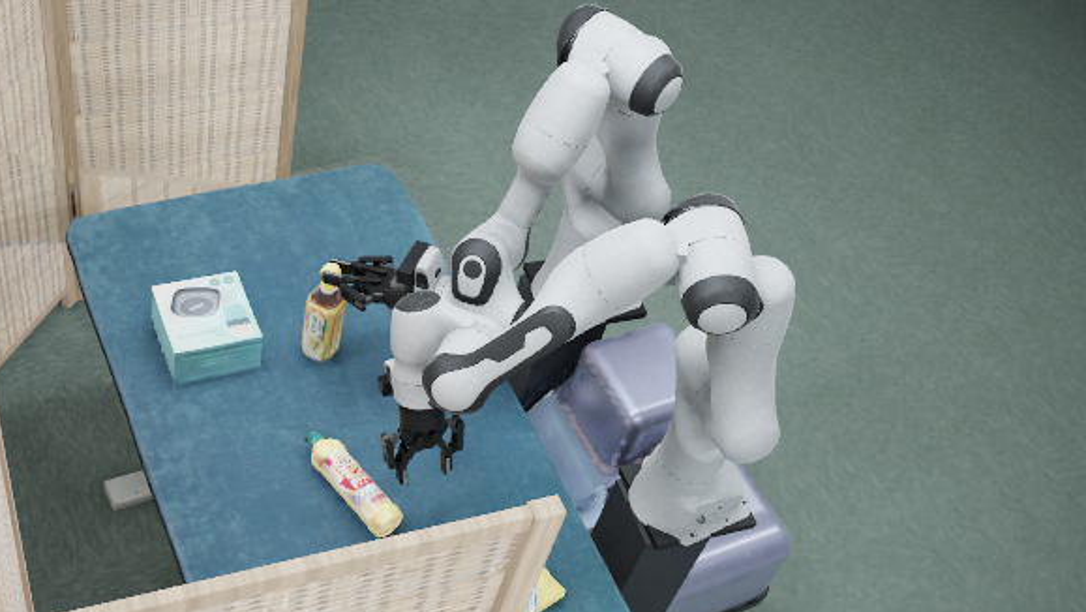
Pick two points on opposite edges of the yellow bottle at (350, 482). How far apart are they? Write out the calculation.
True size ≈ 20.2 cm
Edges: (315, 443), (393, 529)
Size in pixels = sqrt((393 - 315)^2 + (529 - 443)^2) = 116 px
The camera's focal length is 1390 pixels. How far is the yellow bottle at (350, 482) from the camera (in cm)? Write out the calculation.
Depth = focal length * true size / size in pixels = 1390 * 20.2 / 116 = 242.1 cm
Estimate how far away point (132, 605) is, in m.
1.114
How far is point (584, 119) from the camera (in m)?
2.129
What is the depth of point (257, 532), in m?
2.309
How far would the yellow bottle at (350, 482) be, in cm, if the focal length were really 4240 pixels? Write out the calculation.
Depth = focal length * true size / size in pixels = 4240 * 20.2 / 116 = 738.3 cm
